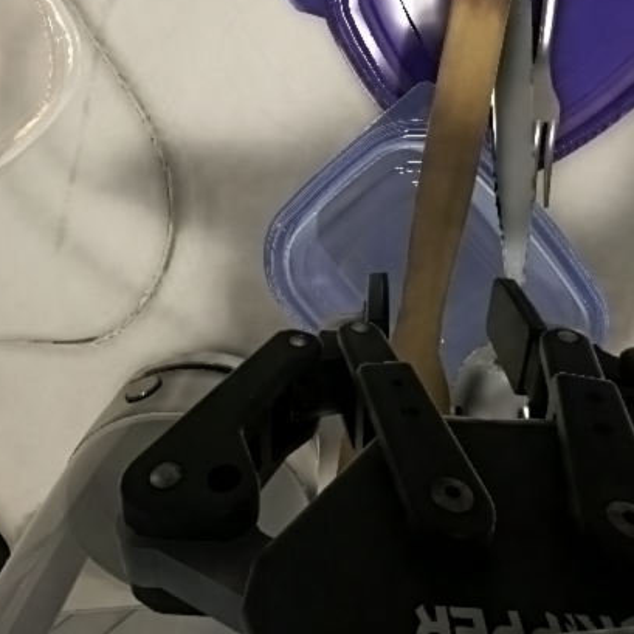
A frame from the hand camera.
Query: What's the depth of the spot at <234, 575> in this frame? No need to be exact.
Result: ~8 centimeters
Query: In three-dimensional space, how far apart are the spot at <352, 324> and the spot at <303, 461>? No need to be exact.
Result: ~19 centimeters
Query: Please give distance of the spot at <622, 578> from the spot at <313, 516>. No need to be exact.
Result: ~4 centimeters
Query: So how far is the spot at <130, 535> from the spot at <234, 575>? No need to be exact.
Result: ~2 centimeters
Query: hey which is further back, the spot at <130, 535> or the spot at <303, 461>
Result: the spot at <303, 461>
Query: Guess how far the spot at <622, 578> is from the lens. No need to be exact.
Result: ~7 centimeters
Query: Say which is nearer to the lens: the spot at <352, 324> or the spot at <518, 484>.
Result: the spot at <518, 484>
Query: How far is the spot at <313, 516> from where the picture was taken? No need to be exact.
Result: ~8 centimeters
